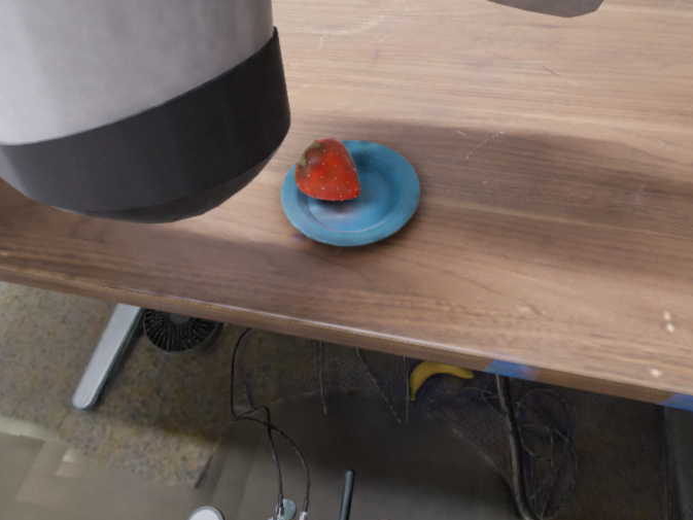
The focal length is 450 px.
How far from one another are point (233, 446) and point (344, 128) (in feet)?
3.06

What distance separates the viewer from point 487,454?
1.03 m

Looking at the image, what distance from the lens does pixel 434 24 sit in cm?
45.3

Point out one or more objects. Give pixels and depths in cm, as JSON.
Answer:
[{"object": "red strawberry", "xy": [322, 167], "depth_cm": 30.2}]

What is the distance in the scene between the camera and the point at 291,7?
0.48 meters

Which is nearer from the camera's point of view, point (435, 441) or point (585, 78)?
point (585, 78)

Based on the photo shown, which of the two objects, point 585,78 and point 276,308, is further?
point 585,78

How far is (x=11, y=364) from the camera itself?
1.24 meters

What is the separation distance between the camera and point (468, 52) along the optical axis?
1.392ft

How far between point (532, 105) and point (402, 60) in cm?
12.7

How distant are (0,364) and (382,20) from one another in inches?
52.72

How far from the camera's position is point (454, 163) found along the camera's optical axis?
0.35m

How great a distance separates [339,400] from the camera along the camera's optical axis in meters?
1.12

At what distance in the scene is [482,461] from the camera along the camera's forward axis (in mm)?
1023

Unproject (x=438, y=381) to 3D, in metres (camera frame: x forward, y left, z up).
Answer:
(1.131, -0.232, -0.306)

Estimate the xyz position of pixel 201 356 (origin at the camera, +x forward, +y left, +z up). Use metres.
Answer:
(1.211, 0.382, -0.256)

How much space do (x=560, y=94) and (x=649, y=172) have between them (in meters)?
0.10

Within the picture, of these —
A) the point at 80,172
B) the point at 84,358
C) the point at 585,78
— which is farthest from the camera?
the point at 84,358
